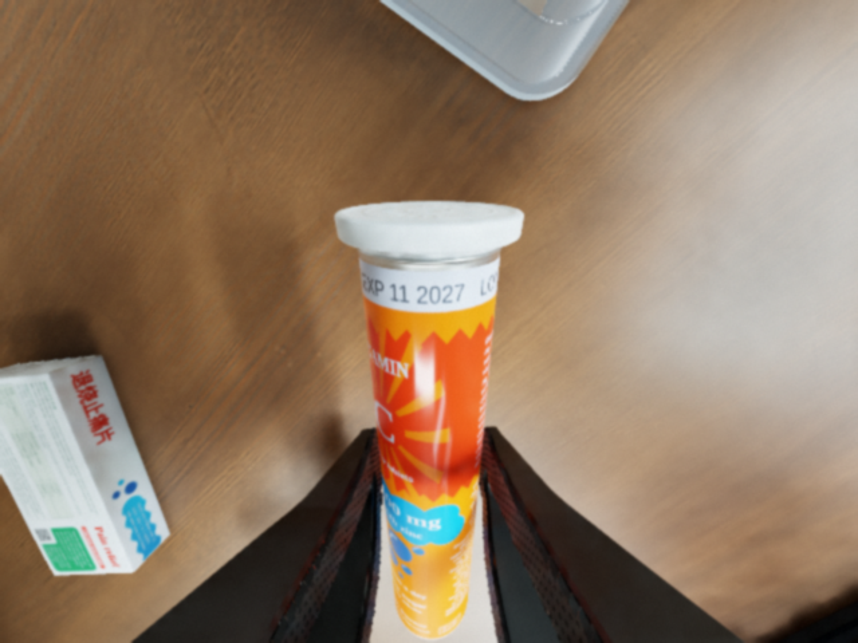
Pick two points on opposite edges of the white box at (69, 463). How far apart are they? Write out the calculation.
Real size ≈ 12.3 cm
Opposite edges: (31, 363), (112, 573)
Size in the image = sqrt((112 - 31)^2 + (573 - 363)^2) = 225 px
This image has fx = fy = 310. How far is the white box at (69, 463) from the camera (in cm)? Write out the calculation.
Distance from the camera = focal length * real size / size in the image = 310 * 12.3 / 225 = 16.9 cm
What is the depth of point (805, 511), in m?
0.172
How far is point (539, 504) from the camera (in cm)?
5.5
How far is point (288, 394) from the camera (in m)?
0.171
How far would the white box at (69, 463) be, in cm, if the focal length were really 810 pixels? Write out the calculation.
Distance from the camera = focal length * real size / size in the image = 810 * 12.3 / 225 = 44.3 cm
